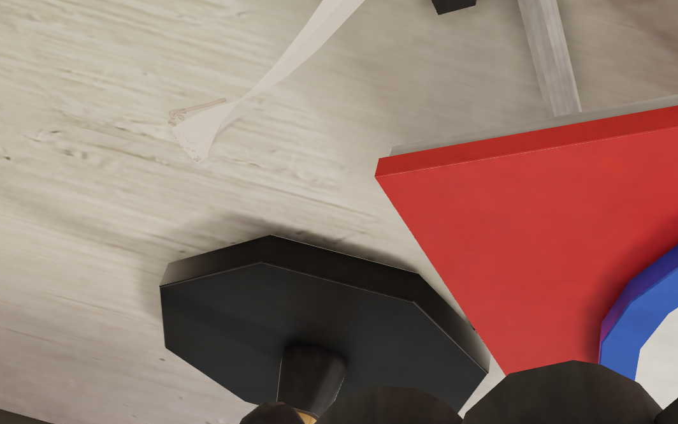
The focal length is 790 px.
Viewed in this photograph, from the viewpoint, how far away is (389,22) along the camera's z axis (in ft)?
0.714

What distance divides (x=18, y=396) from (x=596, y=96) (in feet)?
1.526

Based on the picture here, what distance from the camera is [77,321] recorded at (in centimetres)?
42.1

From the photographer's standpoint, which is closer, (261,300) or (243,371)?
(261,300)

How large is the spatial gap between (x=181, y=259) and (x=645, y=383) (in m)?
0.216

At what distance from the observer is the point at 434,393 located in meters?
0.362

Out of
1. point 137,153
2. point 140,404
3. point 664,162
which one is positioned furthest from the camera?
point 140,404

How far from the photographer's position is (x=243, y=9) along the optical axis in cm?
22.5

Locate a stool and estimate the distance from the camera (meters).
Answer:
(592, 220), 0.147 meters

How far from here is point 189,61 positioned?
0.246 meters

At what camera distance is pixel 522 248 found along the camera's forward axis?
15.8 cm

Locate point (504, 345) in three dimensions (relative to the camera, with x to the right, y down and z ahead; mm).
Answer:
(40, 32, 191)

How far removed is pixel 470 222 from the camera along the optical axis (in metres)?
0.155

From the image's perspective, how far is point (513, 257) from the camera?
0.162 metres

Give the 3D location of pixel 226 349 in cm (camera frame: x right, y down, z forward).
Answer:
(-5.3, 6.5, 37.3)

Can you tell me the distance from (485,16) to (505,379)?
6.01 inches

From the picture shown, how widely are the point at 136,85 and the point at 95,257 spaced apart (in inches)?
4.96

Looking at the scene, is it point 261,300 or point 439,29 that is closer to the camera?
point 439,29
